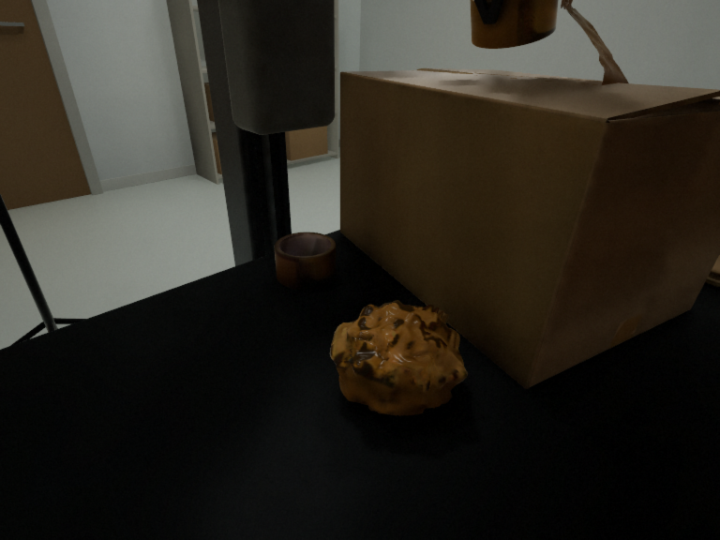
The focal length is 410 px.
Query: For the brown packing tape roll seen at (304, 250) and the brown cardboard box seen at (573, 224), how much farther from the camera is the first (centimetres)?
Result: Around 28.7cm.
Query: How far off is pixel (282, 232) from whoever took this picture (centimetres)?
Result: Around 91.1cm.
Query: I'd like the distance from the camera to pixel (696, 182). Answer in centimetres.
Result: Around 37.3cm.
